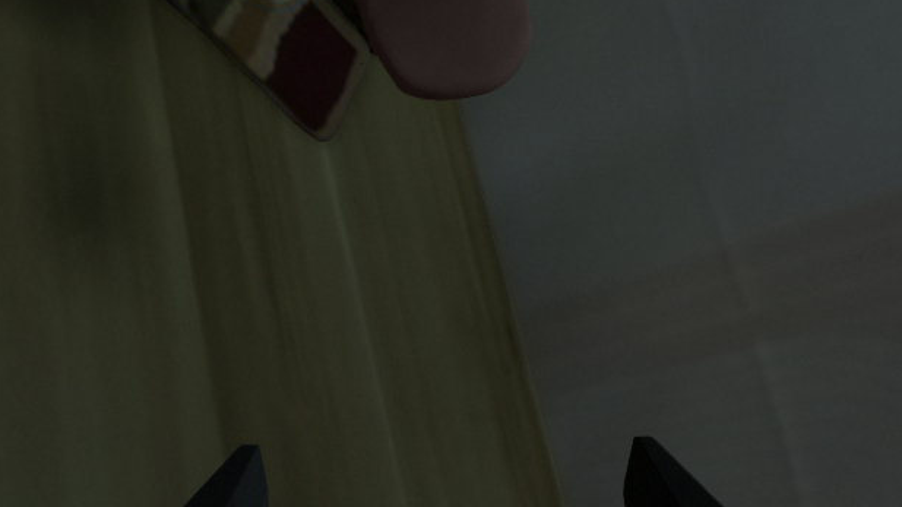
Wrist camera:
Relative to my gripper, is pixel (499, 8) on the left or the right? The answer is right.
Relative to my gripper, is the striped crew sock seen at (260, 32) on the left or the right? The answer is left.
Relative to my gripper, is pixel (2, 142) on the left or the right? The answer is left.
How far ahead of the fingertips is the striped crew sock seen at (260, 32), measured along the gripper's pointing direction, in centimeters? Still 28.3 cm.
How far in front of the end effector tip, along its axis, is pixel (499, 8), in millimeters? Roughly 121 mm ahead of the tips.
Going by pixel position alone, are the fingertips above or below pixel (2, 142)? The fingertips appear below pixel (2, 142) in the picture.
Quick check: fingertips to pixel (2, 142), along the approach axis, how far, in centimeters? 15.1 cm in the pointing direction.
